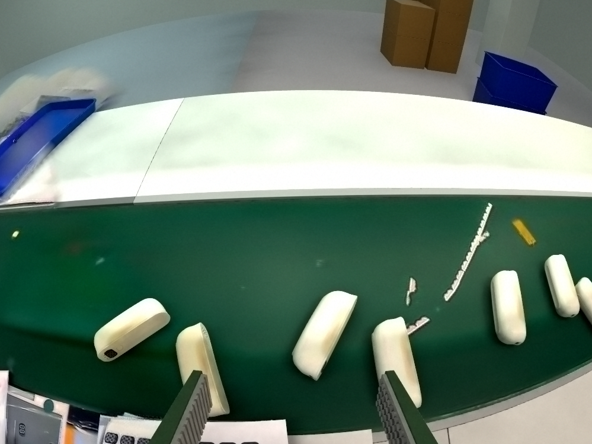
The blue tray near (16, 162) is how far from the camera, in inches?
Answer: Estimated at 23.8in.
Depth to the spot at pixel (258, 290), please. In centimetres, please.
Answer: 39.1cm.
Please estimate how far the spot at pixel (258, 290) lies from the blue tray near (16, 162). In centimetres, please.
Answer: Estimated: 82.8cm.
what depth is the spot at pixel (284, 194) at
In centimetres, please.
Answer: I'd say 49.6cm.
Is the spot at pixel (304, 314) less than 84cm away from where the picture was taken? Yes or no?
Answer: Yes
